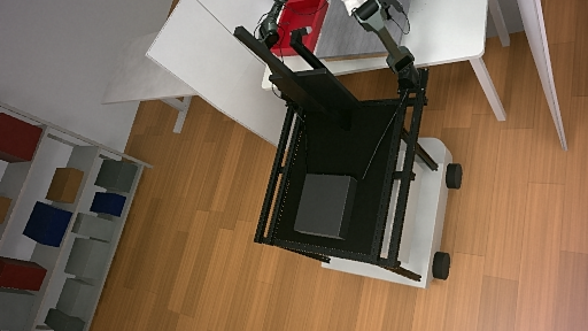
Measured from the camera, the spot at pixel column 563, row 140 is 2.03 m away.
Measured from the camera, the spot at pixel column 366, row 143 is 1.90 m away.
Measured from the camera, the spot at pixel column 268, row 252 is 2.96 m away.
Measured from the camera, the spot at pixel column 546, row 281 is 1.99 m away.
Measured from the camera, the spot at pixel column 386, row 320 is 2.35 m away.
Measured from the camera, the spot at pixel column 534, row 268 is 2.04 m away.
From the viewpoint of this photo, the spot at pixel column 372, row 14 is 1.53 m away.
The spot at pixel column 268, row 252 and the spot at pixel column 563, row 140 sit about 1.87 m from each other.
